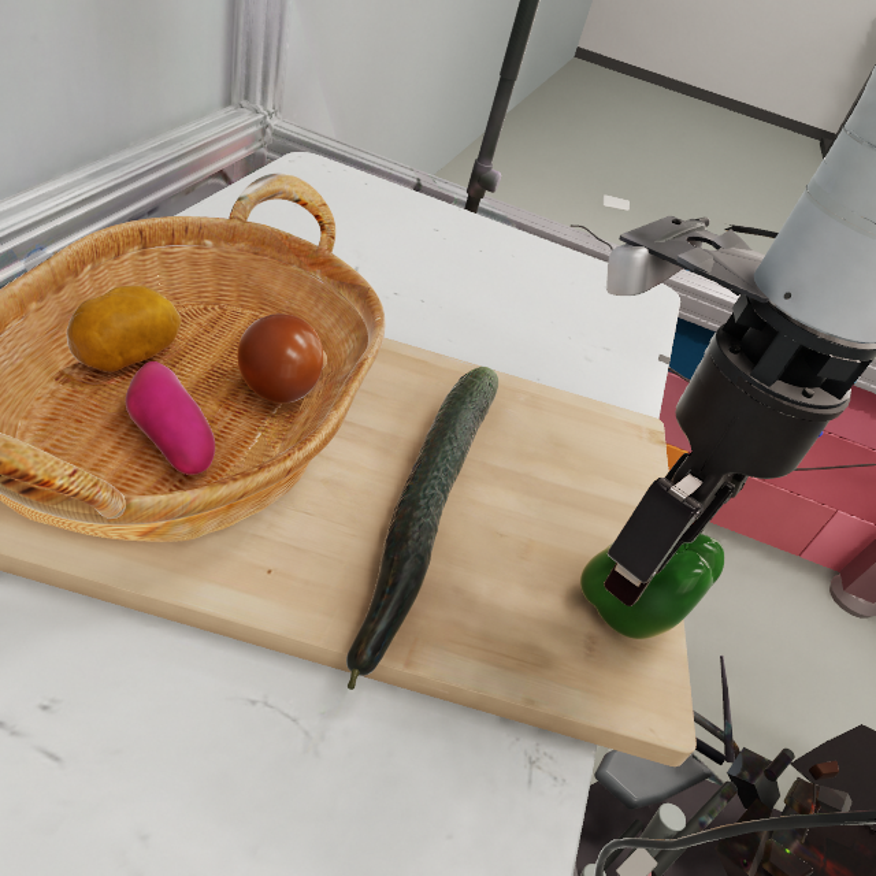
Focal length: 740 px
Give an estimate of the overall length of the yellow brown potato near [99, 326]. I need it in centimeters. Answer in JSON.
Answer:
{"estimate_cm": 8.5}
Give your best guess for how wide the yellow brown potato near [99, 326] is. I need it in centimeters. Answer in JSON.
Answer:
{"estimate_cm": 5.9}
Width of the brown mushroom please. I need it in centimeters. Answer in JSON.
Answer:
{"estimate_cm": 7.0}
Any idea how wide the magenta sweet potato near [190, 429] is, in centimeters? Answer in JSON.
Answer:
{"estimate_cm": 4.4}
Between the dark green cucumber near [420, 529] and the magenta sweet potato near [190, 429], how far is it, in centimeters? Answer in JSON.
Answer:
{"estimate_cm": 17.7}
